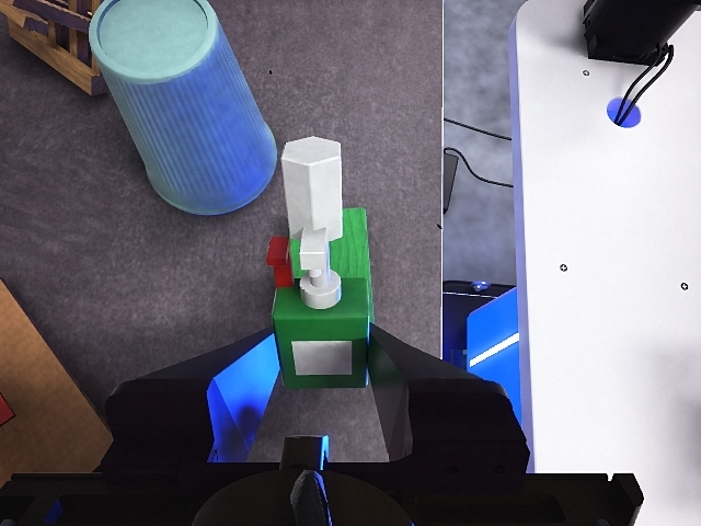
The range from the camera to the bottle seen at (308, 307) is 16.9 cm.
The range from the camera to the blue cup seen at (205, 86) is 19.7 cm.
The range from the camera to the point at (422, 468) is 11.1 cm.
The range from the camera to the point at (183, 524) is 11.1 cm.
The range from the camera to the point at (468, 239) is 110.9 cm.
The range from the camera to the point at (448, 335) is 89.2 cm.
